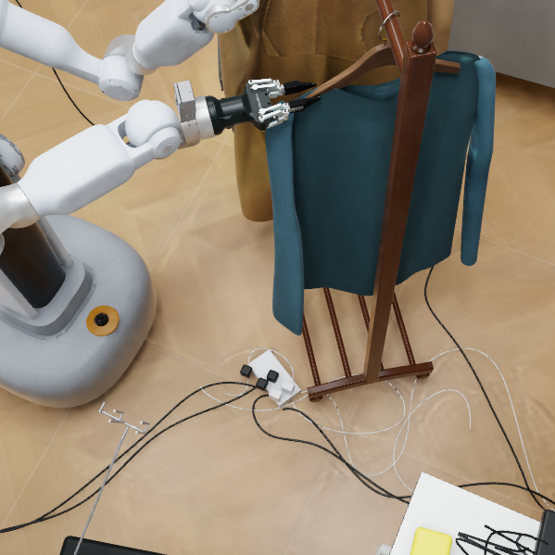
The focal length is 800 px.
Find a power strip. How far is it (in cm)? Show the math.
Pixel: (275, 377)
Opposite edges: (253, 360), (287, 402)
Span in the image = sqrt((287 - 253)^2 + (402 - 360)^2) = 54 px
Real span ≈ 17.3 cm
Depth = focal length * real span / span in the image = 800 * 17.3 / 54 = 256.3 cm
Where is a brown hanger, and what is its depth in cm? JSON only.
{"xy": [376, 58], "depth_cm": 138.8}
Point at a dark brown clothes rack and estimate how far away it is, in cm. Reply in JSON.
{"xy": [409, 123], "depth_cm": 128.3}
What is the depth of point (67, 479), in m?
2.415
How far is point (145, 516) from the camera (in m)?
2.370
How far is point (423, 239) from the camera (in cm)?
189.9
